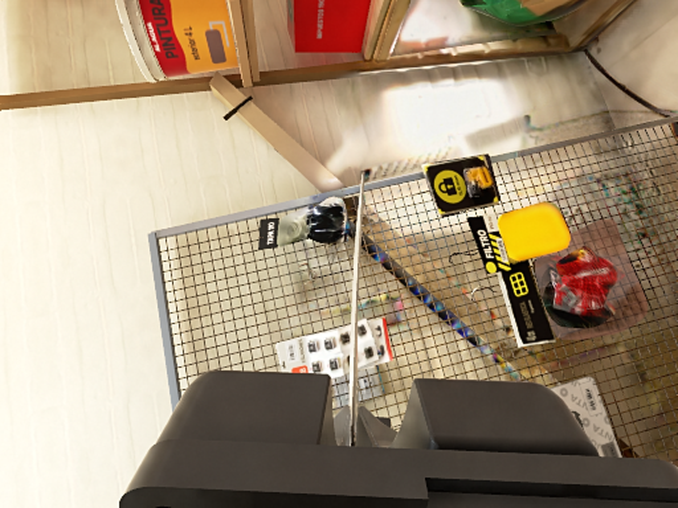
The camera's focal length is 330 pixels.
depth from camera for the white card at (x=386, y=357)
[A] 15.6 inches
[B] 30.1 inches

[B]

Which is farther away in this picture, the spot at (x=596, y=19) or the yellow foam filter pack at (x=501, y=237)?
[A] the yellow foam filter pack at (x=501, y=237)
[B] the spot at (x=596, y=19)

[B]

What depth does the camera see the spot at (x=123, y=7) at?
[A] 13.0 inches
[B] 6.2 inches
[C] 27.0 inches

[C]

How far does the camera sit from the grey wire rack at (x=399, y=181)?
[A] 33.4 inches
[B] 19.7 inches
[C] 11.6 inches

[A]

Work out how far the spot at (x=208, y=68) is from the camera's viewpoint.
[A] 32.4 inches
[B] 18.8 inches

[A]

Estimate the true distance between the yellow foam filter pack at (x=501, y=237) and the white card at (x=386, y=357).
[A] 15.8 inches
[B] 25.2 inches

[A]

